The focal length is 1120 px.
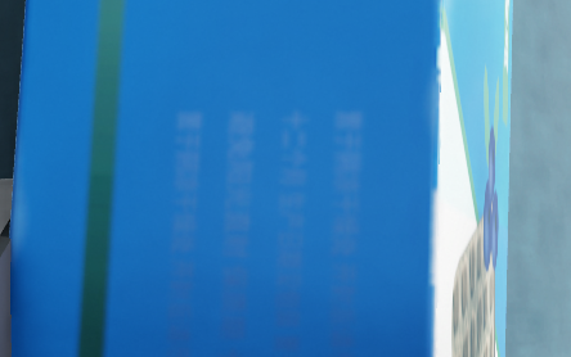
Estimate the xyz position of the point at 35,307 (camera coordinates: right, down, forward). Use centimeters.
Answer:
(-2.8, 1.4, 12.8)

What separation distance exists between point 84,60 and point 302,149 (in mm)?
28

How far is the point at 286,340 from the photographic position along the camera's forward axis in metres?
0.12

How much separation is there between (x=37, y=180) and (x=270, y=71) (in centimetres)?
3.0

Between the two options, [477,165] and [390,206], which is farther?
[477,165]

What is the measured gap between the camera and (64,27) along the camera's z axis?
0.13m

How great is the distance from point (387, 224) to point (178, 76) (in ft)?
0.10

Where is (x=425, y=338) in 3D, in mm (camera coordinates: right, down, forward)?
(15, 17, 116)

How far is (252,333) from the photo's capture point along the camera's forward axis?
0.397 feet

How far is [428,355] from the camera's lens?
11.6 cm

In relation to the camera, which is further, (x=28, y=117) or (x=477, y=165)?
(x=477, y=165)

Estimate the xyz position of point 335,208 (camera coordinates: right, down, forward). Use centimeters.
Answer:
(0.5, 0.3, 12.0)

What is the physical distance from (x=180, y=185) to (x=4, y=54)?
7.0 cm

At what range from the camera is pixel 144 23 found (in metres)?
0.13

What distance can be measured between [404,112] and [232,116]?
0.063 feet

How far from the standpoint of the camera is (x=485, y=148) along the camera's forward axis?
164 millimetres

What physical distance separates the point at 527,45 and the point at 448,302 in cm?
18.7

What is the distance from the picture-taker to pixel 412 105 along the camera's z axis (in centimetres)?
11.9

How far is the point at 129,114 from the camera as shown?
0.13 metres

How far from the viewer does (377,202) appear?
0.12 m
